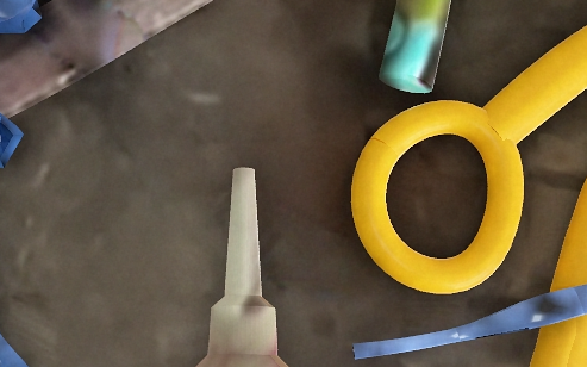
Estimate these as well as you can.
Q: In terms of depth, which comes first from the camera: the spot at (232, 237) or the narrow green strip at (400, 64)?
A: That would be the spot at (232, 237).
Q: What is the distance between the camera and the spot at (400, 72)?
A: Around 17.5 centimetres.
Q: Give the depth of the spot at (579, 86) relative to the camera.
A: That's 18.1 centimetres.
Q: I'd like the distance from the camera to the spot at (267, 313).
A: The depth is 14.5 centimetres.
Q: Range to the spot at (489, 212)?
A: About 17.5 centimetres from the camera.
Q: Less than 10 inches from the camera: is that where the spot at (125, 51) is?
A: Yep
